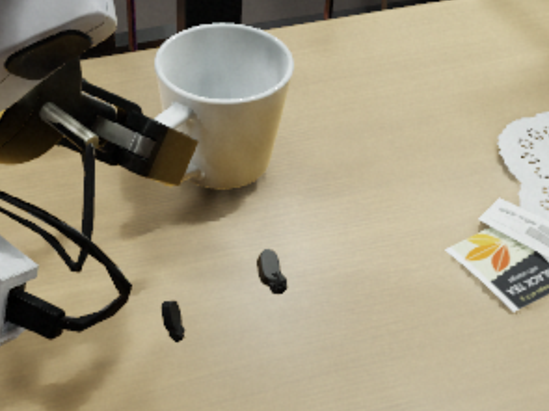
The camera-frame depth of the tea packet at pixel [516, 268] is 0.552 m.
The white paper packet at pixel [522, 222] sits 0.581 m from the camera.
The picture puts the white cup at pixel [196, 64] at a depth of 0.601 m.
